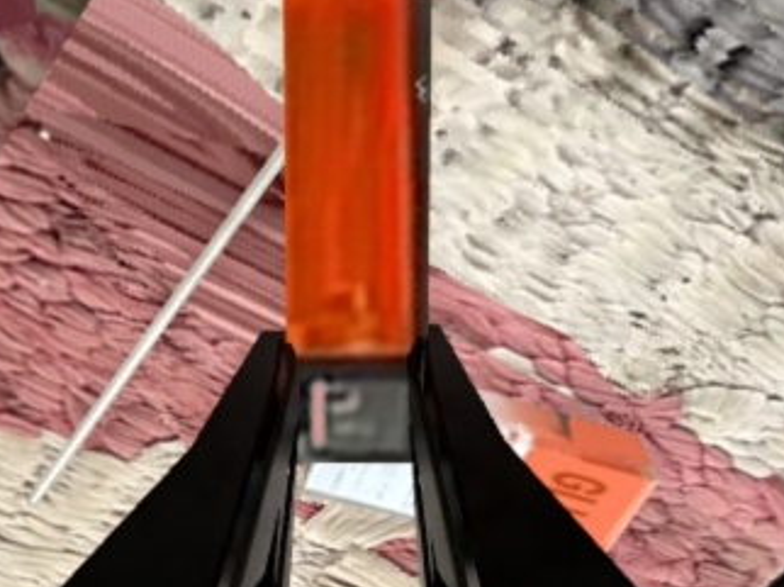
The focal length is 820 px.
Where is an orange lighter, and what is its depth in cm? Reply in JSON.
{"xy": [373, 66], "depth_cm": 12.3}
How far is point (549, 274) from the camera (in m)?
0.229
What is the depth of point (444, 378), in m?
0.115
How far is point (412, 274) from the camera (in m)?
0.126
